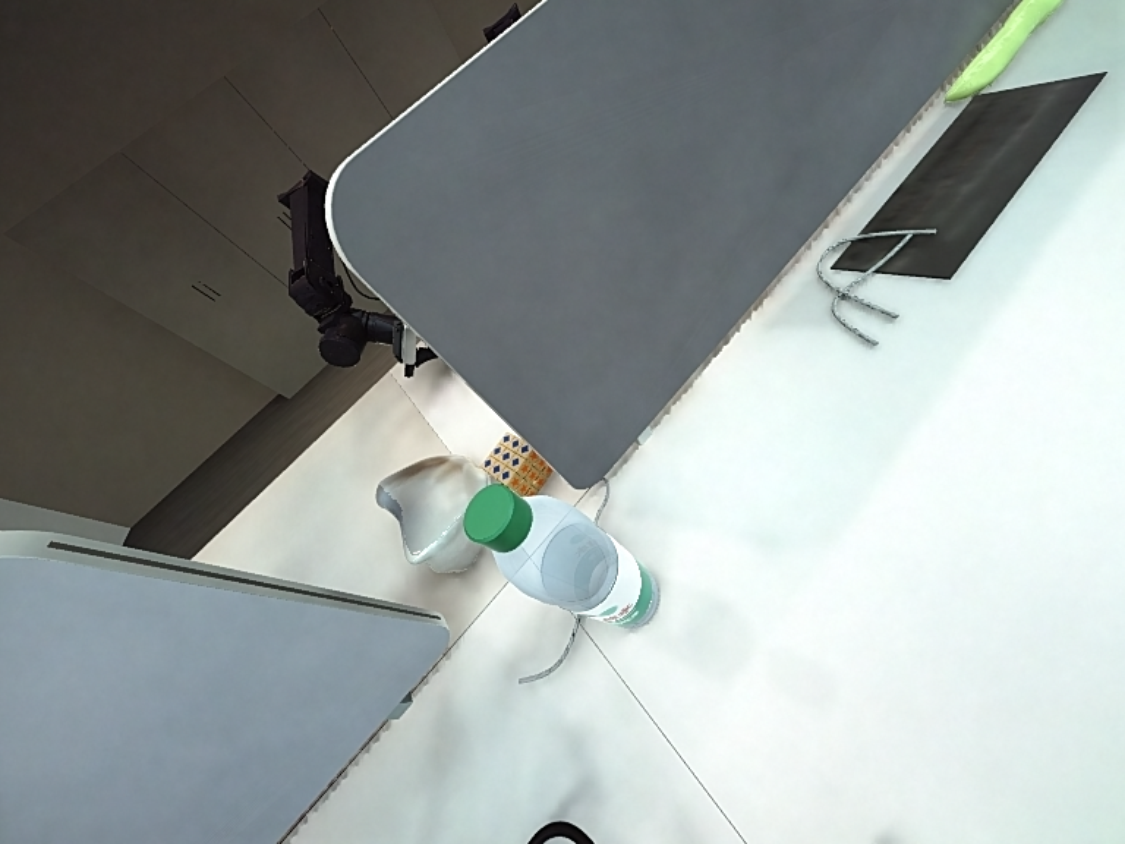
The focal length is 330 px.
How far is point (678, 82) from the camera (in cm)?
22.6
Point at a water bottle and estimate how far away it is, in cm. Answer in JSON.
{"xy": [541, 534], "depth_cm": 16.5}
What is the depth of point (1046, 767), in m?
0.180
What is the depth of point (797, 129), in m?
0.326
